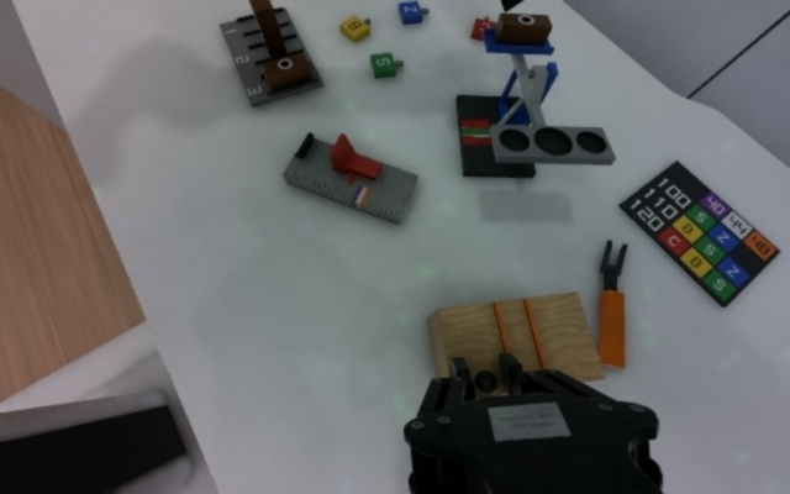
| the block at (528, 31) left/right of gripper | right |
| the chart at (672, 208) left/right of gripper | right |
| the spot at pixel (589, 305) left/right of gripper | right |
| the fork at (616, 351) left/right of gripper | right |
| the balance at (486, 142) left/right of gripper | right |
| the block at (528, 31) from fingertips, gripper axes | 64 mm right; 260 mm up; 100 mm forward |
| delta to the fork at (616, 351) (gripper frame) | 119 mm right; 10 mm down; 61 mm forward |
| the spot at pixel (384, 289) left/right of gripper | left |
